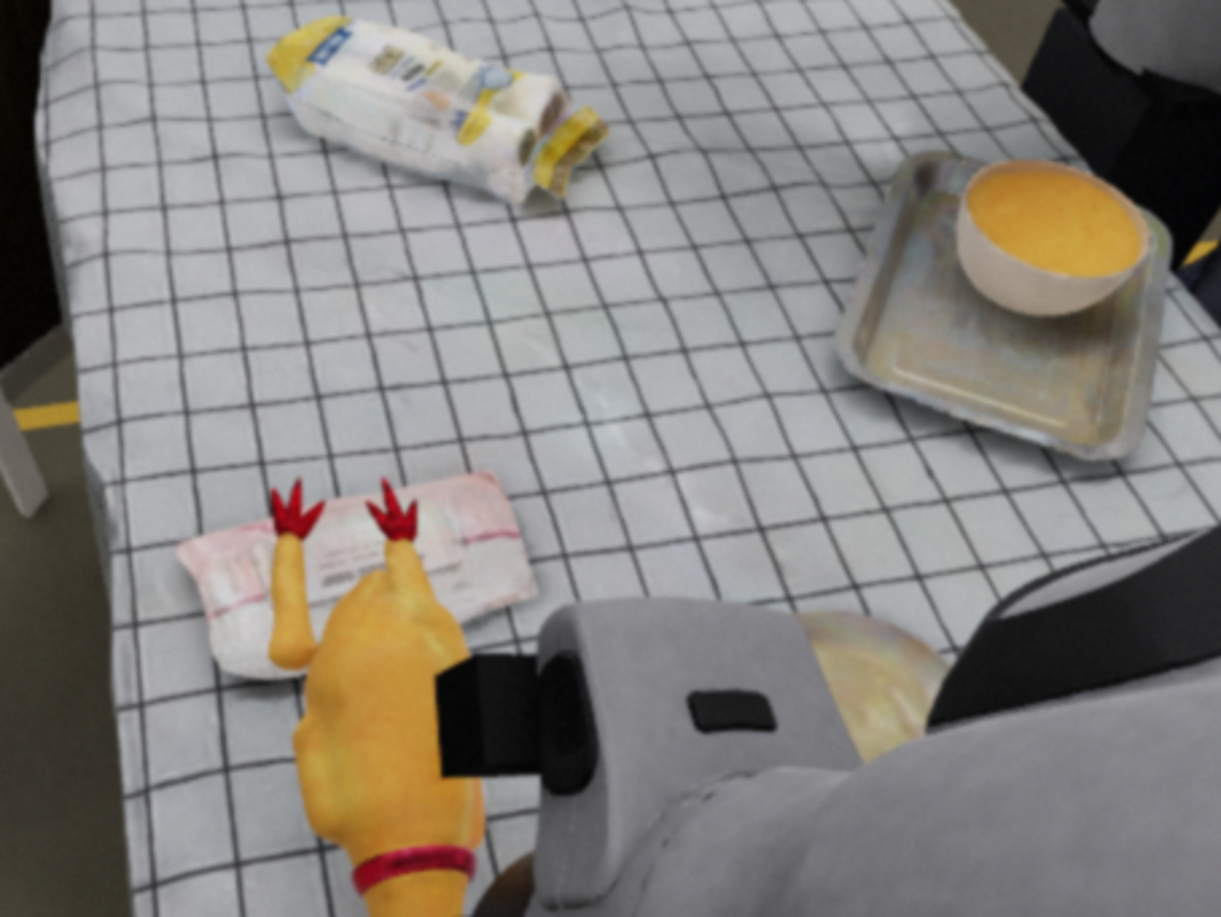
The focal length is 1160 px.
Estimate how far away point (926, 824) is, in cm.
15.7
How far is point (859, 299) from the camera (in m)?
0.723
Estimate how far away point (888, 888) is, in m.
0.155
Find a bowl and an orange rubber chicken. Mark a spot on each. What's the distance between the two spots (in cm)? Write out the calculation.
Bowl: pixel (974, 248), depth ≈ 71.1 cm
Orange rubber chicken: pixel (369, 789), depth ≈ 39.8 cm
Difference across the image ≈ 44.0 cm
Depth difference = 71.1 - 39.8 = 31.3 cm
Distance = sqrt(difference across the image^2 + depth difference^2) = sqrt(44.0^2 + 31.3^2) = 54.0 cm
